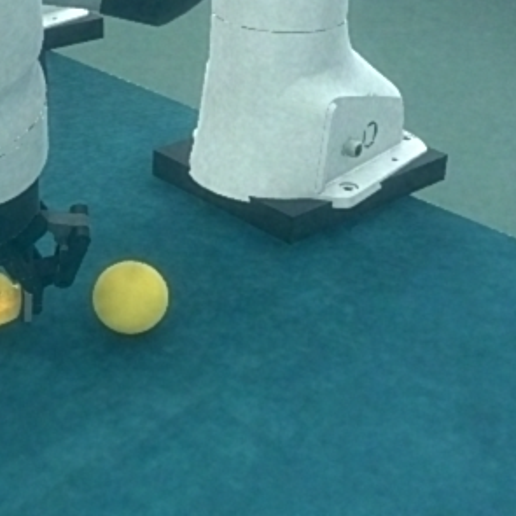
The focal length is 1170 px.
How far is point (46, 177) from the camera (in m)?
1.02
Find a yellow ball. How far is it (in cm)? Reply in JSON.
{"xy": [123, 308], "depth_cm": 77.7}
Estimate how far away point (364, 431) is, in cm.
72.7
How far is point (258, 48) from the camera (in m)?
0.91
